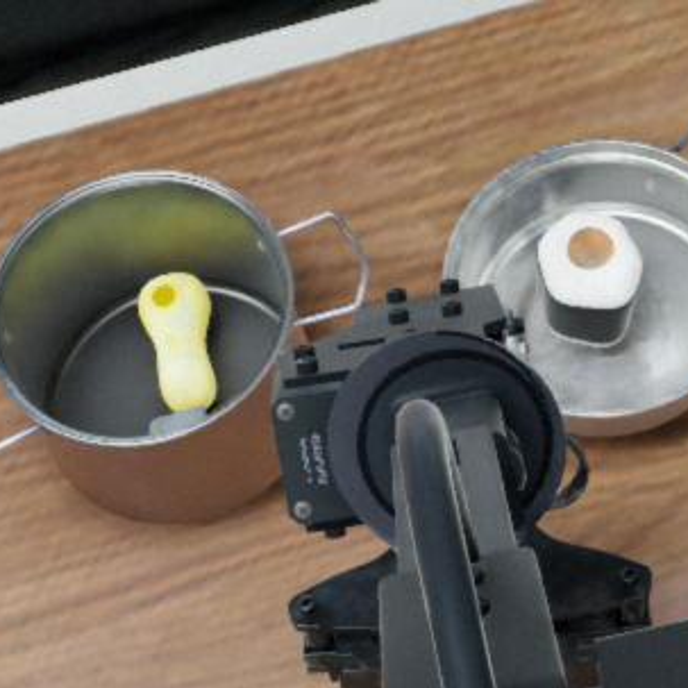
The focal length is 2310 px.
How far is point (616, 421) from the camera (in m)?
0.731
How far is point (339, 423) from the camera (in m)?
0.481
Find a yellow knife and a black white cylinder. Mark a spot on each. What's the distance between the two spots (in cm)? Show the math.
Yellow knife: at (171, 312), depth ≈ 75.7 cm
Black white cylinder: at (584, 312), depth ≈ 73.5 cm
Difference in the image plane ≈ 13.4 cm
Depth difference = 75.7 - 73.5 = 2.2 cm
Total distance = √(difference in the image plane² + depth difference²) = √(13.4² + 2.2²) = 13.6 cm
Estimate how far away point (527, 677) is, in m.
0.316
